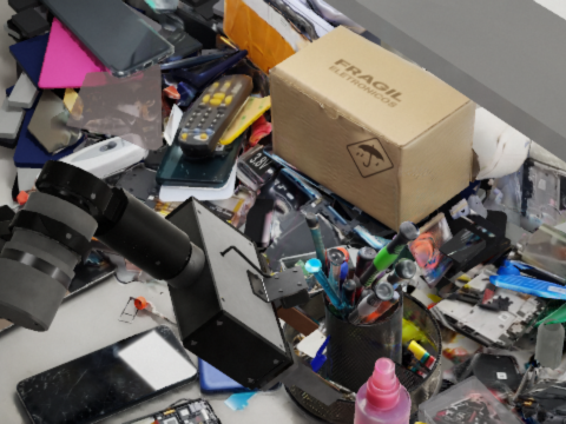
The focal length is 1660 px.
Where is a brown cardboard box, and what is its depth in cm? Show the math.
Location: (413, 150)
Edge pixels: (276, 65), (466, 186)
Apparent span = sqrt((466 - 276)^2 + (186 - 65)^2) = 225 px
Real span: about 22.4 cm
Depth = focal length * real span / apparent span = 1660 * 22.4 / 225 = 165.3 cm
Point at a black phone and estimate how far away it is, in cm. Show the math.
Location: (159, 369)
Edge pixels: (28, 412), (184, 351)
Apparent span = sqrt((184 - 28)^2 + (412 - 351)^2) = 168 px
Real span: about 15.9 cm
Depth = focal length * real span / apparent span = 1660 * 15.9 / 168 = 157.1 cm
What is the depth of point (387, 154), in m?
1.561
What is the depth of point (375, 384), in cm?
139.9
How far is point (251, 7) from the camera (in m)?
1.778
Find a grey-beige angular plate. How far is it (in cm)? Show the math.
Location: (45, 120)
Edge pixels: (34, 137), (67, 110)
Apparent span = sqrt((67 - 34)^2 + (137 - 110)^2) = 43 px
Real span: about 4.8 cm
Depth = focal length * real span / apparent span = 1660 * 4.8 / 43 = 185.3 cm
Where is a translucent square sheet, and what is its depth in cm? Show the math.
Location: (110, 105)
Edge pixels: (72, 108), (161, 107)
Apparent span = sqrt((161 - 72)^2 + (108 - 107)^2) = 89 px
Real span: about 9.3 cm
Depth = focal length * real span / apparent span = 1660 * 9.3 / 89 = 173.5 cm
